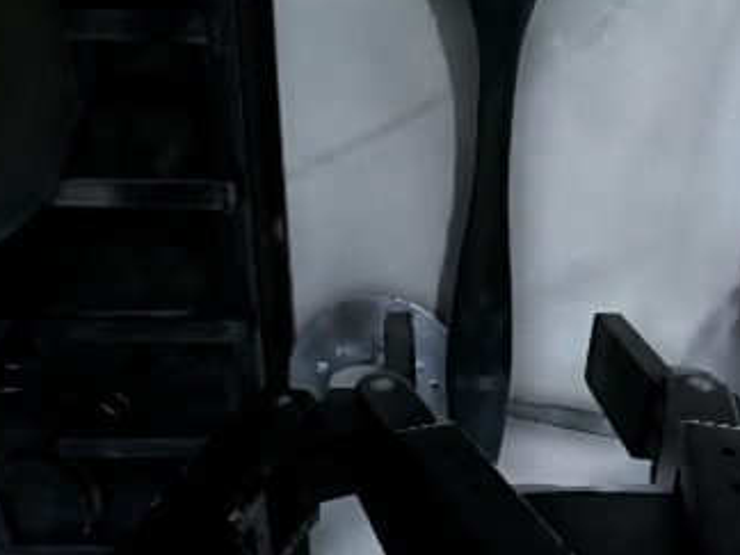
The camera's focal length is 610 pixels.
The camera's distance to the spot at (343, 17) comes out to 26 centimeters.
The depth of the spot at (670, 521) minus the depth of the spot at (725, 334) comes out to -21 centimeters.
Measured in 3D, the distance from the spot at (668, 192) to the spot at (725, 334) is 8 centimeters.
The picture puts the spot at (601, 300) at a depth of 29 centimeters.
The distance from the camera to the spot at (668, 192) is 27 centimeters.
